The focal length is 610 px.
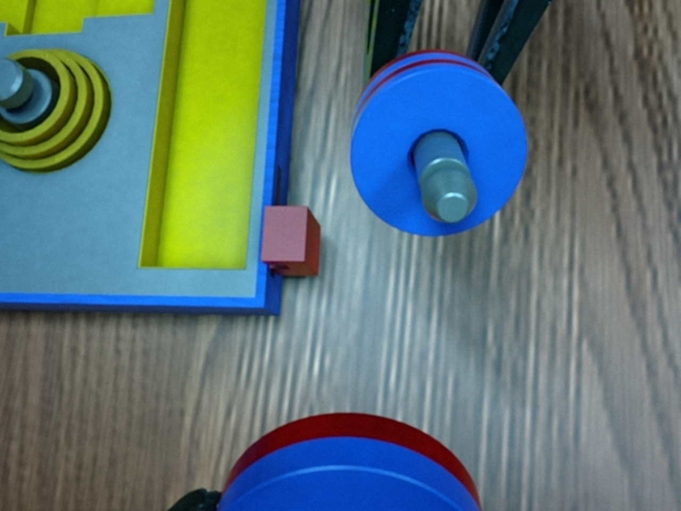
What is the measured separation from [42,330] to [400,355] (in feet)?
0.54

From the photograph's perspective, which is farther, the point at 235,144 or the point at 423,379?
the point at 235,144

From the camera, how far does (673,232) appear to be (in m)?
0.25

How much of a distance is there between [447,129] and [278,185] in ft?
0.46

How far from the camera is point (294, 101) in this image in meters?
0.29

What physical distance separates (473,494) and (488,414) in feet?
0.56

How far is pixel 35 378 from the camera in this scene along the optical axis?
27.7 centimetres

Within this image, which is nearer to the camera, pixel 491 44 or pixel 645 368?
pixel 491 44

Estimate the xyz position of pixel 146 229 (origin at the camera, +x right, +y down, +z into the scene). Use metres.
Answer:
(-0.082, -0.011, 0.259)

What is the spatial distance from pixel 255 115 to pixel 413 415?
5.85 inches

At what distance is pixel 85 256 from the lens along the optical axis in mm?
257

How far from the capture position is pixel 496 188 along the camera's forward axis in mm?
135

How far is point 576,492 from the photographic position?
233 millimetres

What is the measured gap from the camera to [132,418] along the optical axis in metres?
0.27

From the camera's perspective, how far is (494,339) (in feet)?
0.82

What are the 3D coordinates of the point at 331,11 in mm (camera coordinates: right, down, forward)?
(-5, -118, 297)

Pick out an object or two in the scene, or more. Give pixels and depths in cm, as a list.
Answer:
- rod (448, 192): 10.7 cm
- red-blue ring (488, 141): 13.0 cm

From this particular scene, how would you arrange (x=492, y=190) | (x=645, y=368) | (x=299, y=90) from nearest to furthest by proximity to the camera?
(x=492, y=190)
(x=645, y=368)
(x=299, y=90)
